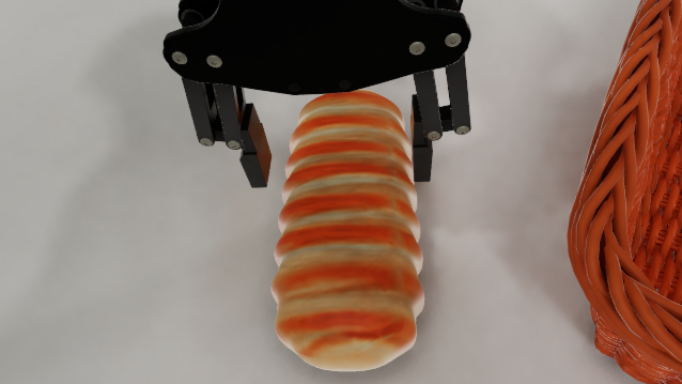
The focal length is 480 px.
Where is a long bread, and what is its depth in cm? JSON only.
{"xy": [325, 292], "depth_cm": 18.2}
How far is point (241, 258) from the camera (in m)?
0.24
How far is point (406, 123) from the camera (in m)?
0.28
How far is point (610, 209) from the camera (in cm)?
12.6
